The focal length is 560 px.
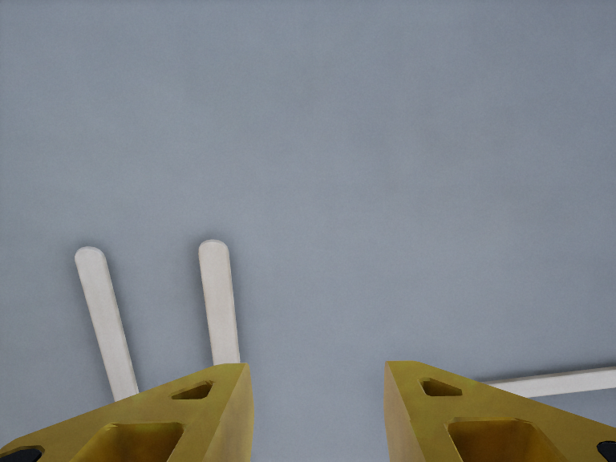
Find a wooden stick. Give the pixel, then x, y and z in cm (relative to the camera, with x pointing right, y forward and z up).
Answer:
(216, 318), at (-2.1, 13.0, -2.0)

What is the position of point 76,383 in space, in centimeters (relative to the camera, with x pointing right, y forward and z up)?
(-5.9, 14.4, -3.9)

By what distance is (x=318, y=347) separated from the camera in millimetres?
137

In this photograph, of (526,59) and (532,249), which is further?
(532,249)

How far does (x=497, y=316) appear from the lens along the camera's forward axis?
0.431ft

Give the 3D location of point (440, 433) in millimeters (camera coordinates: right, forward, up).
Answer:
(16, 68, -24)

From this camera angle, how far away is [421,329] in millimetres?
134

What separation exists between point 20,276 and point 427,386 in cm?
9.4

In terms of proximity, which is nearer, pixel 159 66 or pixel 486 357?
pixel 159 66

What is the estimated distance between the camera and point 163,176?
0.372 ft

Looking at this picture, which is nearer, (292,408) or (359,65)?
(359,65)

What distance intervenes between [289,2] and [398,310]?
0.234 ft

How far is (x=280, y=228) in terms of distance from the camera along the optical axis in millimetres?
120

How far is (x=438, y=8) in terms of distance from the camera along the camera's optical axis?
0.316 feet

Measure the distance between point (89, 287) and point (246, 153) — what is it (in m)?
0.048

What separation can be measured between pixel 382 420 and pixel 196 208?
7.8cm

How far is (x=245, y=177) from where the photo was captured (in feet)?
0.372

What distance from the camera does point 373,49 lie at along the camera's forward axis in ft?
0.328
